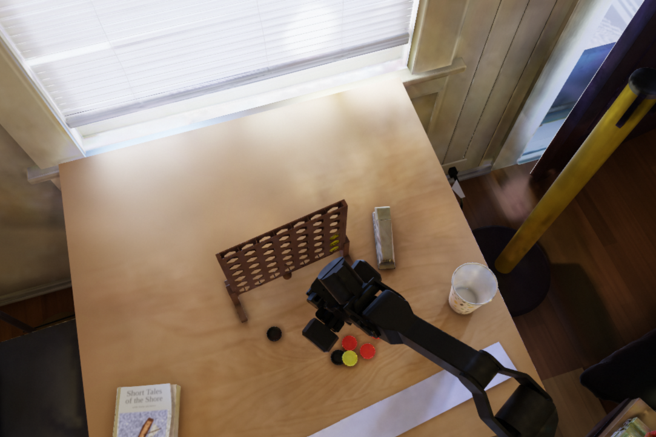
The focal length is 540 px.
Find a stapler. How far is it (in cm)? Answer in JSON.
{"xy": [381, 213], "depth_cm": 119.6}
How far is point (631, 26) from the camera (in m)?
1.416
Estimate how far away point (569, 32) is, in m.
1.504
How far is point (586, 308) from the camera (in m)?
1.909
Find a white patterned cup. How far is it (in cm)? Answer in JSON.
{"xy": [469, 298], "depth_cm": 116.1}
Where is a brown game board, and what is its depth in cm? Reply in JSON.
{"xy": [293, 238], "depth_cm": 101.9}
